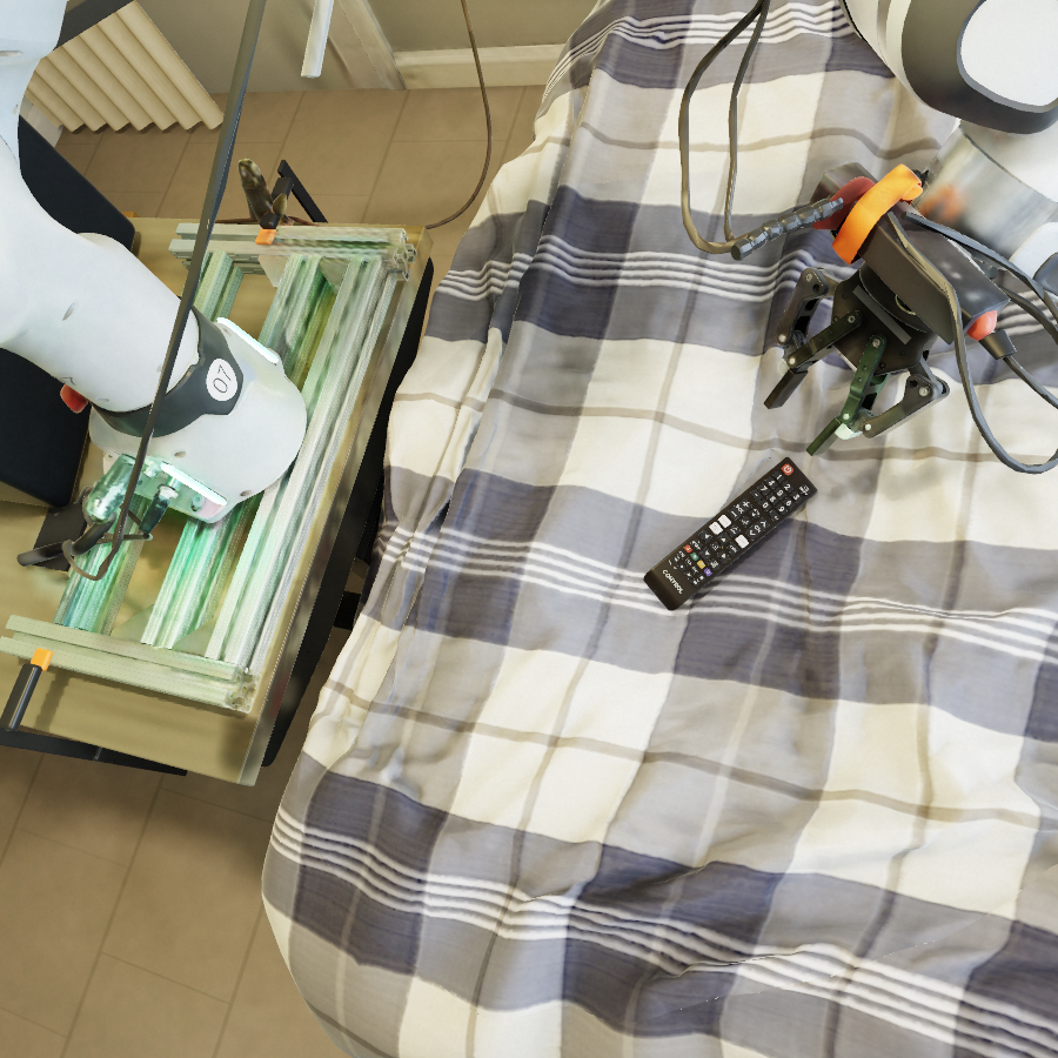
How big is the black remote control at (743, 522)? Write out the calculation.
Physical size ~ 17.0 cm
Edge pixels: (655, 595), (803, 473)
Size in pixels = sqrt((803 - 655)**2 + (595 - 473)**2) = 192 px
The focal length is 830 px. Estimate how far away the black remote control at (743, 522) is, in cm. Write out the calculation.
Depth = focal length * physical size / size in pixels = 830 * 17.0 / 192 = 73.5 cm
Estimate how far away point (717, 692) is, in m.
0.72
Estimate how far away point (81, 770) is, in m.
1.69
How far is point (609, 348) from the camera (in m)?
0.81
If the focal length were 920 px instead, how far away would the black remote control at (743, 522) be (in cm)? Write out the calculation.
Depth = focal length * physical size / size in pixels = 920 * 17.0 / 192 = 81.5 cm
